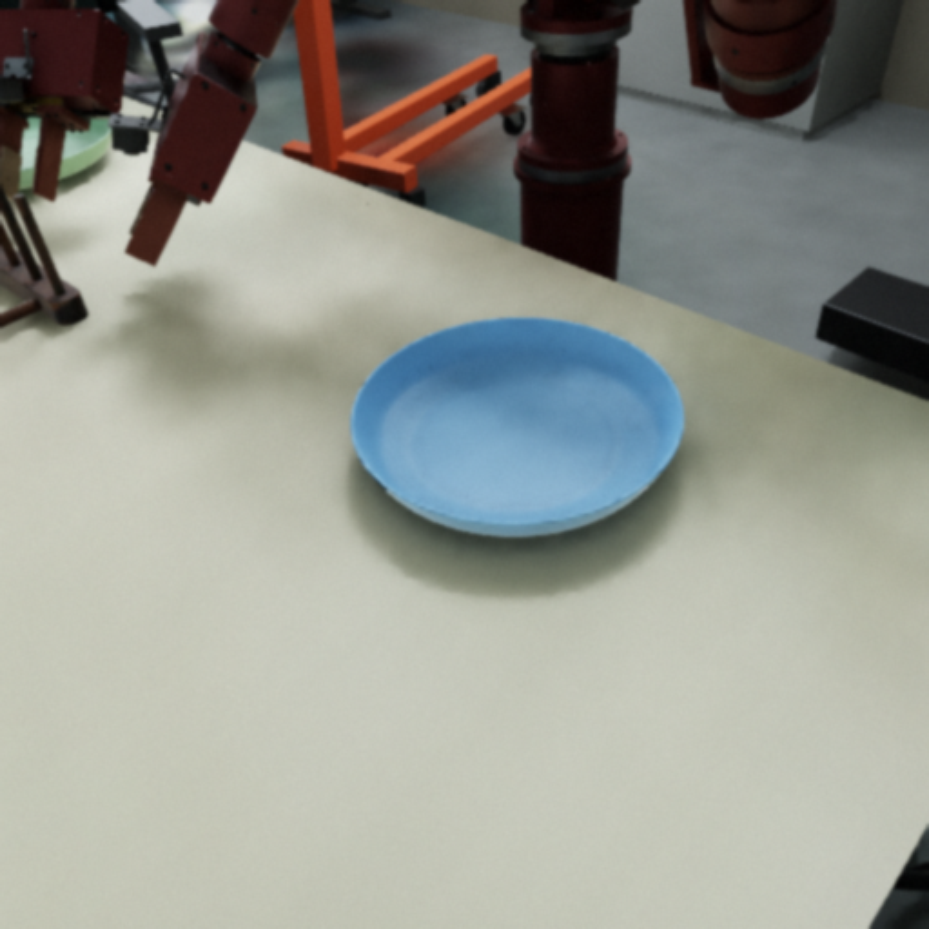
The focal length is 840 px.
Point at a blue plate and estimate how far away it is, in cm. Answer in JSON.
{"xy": [563, 400], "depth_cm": 53.3}
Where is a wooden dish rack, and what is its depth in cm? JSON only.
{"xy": [17, 265], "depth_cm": 68.0}
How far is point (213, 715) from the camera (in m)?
0.38
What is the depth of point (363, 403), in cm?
51.1
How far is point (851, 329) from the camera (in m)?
1.74
